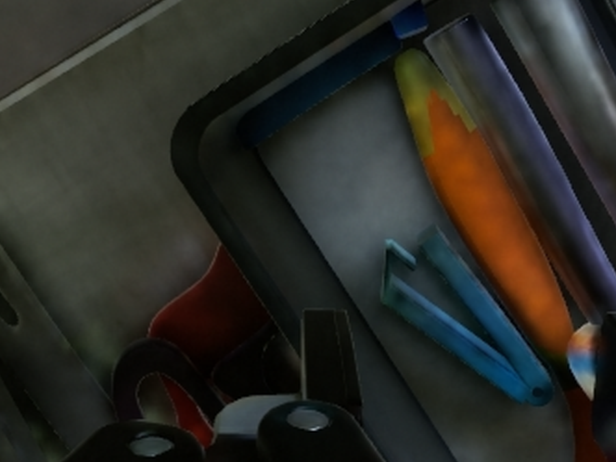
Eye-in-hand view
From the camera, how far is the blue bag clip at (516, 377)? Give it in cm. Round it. 31 centimeters
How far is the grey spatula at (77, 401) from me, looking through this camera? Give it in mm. 333 millimeters
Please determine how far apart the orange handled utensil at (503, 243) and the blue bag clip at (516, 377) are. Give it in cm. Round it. 4 centimeters
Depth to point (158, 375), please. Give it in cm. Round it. 33 centimeters
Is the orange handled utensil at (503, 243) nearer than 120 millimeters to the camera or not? no
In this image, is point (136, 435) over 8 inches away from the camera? no
